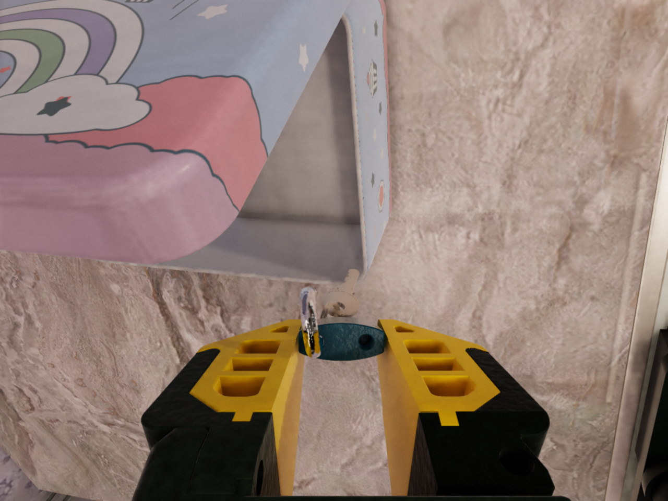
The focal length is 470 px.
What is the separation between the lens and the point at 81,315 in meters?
0.42

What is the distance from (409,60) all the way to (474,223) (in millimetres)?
95

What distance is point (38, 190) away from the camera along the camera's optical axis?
79 mm

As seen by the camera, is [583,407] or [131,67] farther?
[583,407]

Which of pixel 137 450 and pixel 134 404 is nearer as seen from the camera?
pixel 134 404

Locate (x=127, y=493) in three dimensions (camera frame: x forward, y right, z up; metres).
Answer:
(0.606, -0.269, -0.316)

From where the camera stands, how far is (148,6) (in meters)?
0.13

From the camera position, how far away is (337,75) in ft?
0.77

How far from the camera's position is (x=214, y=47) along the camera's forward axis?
10.2cm

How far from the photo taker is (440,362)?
0.12 m

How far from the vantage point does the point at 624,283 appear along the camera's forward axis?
0.26 meters

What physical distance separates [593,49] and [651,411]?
0.21 m

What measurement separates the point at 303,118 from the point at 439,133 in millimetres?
73

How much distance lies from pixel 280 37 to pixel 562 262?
0.703 feet

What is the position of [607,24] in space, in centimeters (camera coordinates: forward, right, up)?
(19.5, 11.4, 9.4)

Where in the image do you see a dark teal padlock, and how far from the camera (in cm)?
[339,335], 13.4 cm

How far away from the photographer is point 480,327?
29.9 cm

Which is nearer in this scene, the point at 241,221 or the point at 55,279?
the point at 241,221
